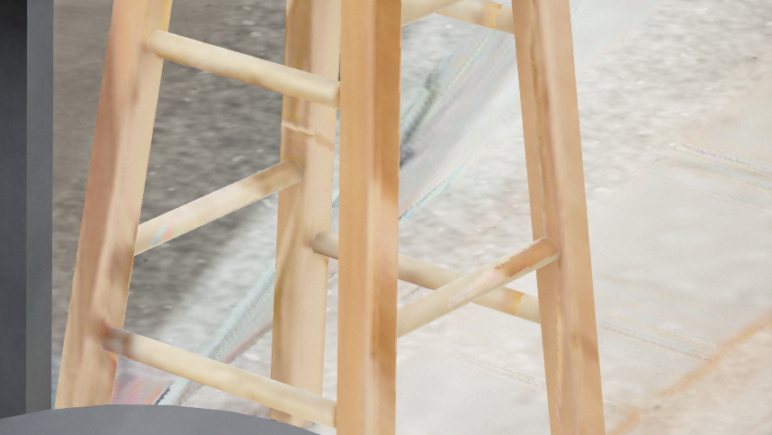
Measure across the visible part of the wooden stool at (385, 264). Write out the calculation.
Physical span ≈ 37.4 cm
Opposite edges: (75, 264), (591, 264)
Apparent span = 591 - 75 = 516 px
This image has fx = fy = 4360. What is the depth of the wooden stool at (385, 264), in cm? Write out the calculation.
Distance = focal length × physical span / apparent span = 4360 × 37.4 / 516 = 316.0 cm
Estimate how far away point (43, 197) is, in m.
2.54
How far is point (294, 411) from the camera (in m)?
3.04
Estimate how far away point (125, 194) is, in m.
3.09
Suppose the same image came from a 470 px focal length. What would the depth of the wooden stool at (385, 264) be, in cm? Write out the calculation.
Distance = focal length × physical span / apparent span = 470 × 37.4 / 516 = 34.1 cm
